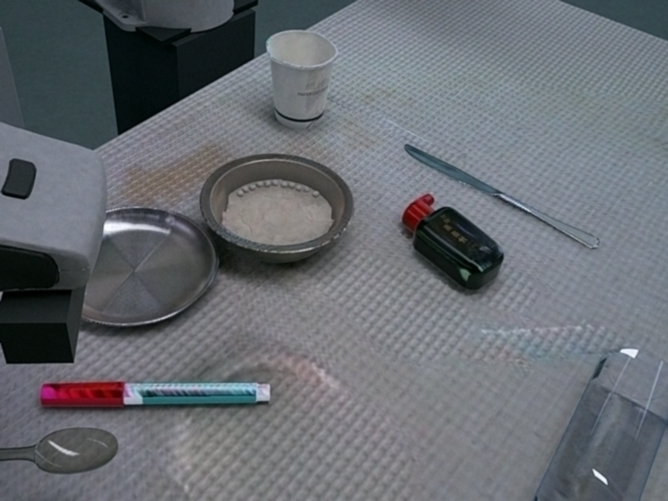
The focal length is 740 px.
the white paper cup at x=297, y=88 camera range (centimetres) ... 75
camera-to-metal bowl at x=218, y=195 distance (centimetres) ... 66
camera proximity the surface at x=151, y=200 vs the surface at x=133, y=486 ... surface at x=133, y=486
